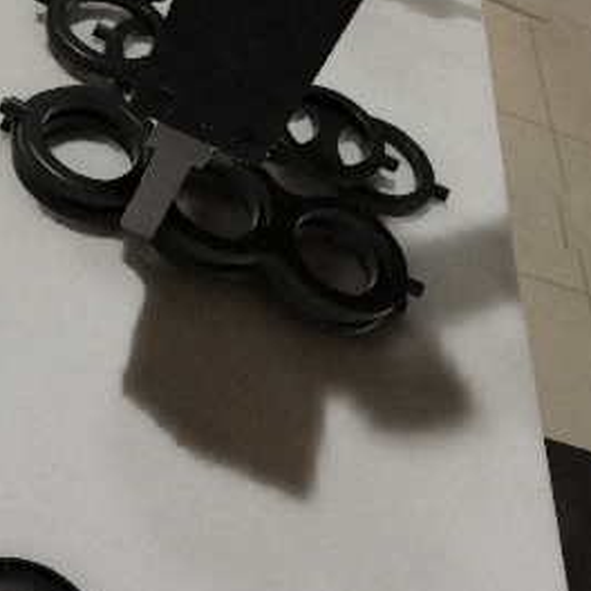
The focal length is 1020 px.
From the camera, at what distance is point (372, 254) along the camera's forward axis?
44.2 centimetres

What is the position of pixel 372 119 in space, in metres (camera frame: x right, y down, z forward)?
(0.037, -0.085, 0.495)

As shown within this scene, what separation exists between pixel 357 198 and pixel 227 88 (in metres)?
0.197

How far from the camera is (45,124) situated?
0.413 metres

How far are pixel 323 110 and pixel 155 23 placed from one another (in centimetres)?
9.1

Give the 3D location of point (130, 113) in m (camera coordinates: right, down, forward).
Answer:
(-0.068, -0.076, 0.418)

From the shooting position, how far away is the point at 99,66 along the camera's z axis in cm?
43.8

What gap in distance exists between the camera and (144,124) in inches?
16.44

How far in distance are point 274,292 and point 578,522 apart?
0.602 metres

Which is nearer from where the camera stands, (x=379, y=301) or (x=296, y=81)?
(x=296, y=81)

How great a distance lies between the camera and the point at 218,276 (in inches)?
16.16

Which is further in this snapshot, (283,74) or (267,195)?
(267,195)

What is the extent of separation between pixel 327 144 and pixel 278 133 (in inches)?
7.61

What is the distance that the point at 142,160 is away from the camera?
41.5 cm

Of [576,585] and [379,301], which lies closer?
[379,301]

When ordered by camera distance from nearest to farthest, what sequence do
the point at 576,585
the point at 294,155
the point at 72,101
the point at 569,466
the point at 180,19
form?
the point at 180,19, the point at 72,101, the point at 294,155, the point at 576,585, the point at 569,466

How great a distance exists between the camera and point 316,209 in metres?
0.432

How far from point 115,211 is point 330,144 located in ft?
0.407

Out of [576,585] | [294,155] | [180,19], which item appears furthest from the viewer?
[576,585]

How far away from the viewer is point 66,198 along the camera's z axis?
1.289 feet

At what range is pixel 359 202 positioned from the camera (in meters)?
0.474

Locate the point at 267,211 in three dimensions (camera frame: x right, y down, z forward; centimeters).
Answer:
(-1.2, -3.5, 42.5)

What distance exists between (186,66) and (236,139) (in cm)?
2.7
